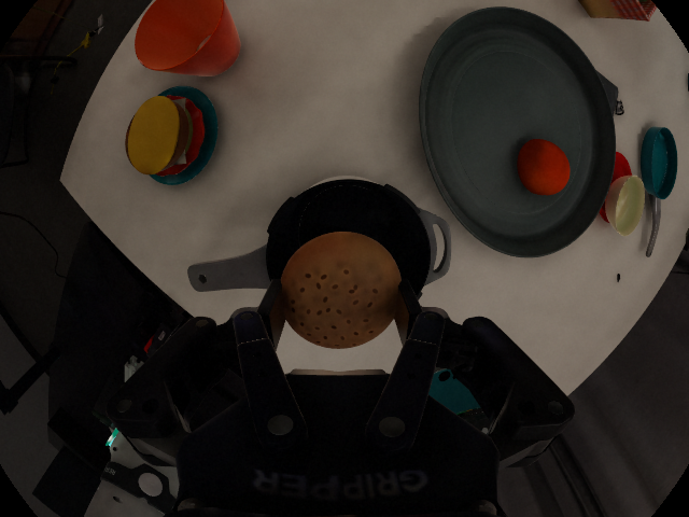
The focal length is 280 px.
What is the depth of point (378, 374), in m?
0.080
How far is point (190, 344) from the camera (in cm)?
8.6
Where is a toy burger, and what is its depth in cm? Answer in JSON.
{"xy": [148, 152], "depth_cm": 18.2}
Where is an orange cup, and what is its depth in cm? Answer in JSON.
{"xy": [163, 41], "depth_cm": 14.7}
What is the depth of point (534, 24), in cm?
15.4
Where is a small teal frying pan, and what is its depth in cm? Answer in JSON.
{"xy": [646, 179], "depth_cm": 21.7}
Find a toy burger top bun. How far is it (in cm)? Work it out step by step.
Pixel: (356, 294)
Opposite edges: (282, 290), (398, 290)
Size in the image = 398 - 282 = 116 px
True size ≈ 5.8 cm
Distance = focal length * true size / size in the image = 280 * 5.8 / 116 = 14.0 cm
